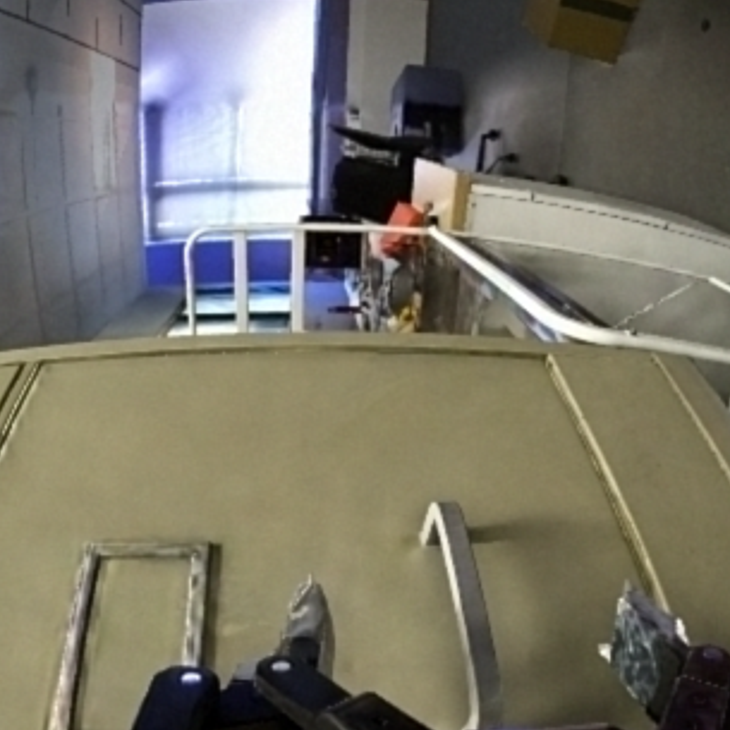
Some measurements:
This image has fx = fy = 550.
The 3D distance between the surface at (707, 546) and the surface at (338, 647) comes to 181 mm.
The surface at (592, 513) has a depth from the camera of 234 mm.
The distance from the camera to the surface at (580, 376) is 313 mm.
Comparing the surface at (338, 647) and the surface at (238, 341), the smaller distance from the camera belongs to the surface at (338, 647).
The surface at (580, 376) and the surface at (592, 513) sit about 102 mm from each other.
A string stretched from the surface at (549, 671) to the surface at (238, 341) would measure 234 mm.
Relative to the camera, the surface at (549, 671) sits at a depth of 170 mm.
